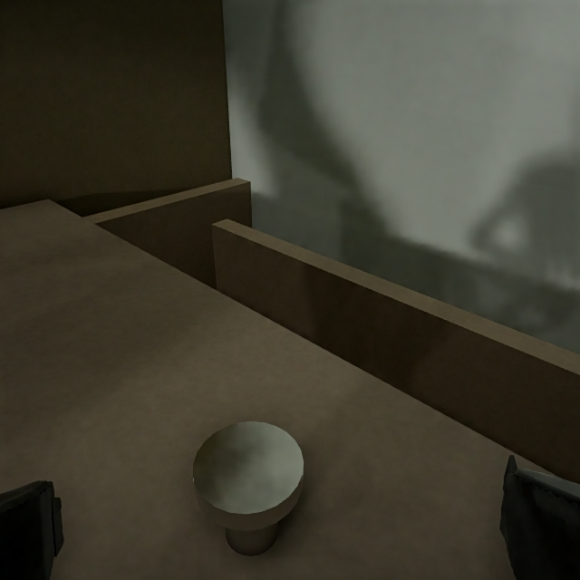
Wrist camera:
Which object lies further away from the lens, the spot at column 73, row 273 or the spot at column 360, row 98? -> spot at column 360, row 98
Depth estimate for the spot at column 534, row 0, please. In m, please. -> 0.217
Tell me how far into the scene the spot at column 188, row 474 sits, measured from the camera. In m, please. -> 0.112
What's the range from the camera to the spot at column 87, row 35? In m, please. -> 0.288
